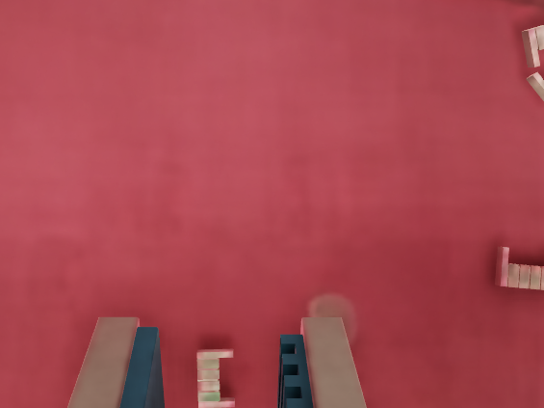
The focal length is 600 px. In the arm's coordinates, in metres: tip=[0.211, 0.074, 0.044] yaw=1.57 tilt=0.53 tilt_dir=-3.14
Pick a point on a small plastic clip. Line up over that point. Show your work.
Small plastic clip: pixel (208, 372)
Spot straight below the gripper: (225, 334)
Gap right in the picture: about -0.003 m
Gap up in the picture: about -0.007 m
Picture right, in the arm's axes = (cos(yaw), sin(yaw)) = (cos(1.57), sin(1.57)) = (0.001, 1.000)
Picture up, in the arm's axes = (-sin(yaw), cos(yaw)) = (-1.000, 0.001)
Move = gap right * picture right + gap up * picture up = -0.003 * (0.001, 1.000) + (-0.007) * (-1.000, 0.001) = (0.007, -0.003) m
Goal = tip + move = (0.211, 0.074) + (0.007, -0.003) = (0.218, 0.071) m
Distance to move = sqrt(0.007^2 + (-0.003)^2) = 0.008 m
Already lined up (within 0.02 m)? 0.008 < 0.02, so yes
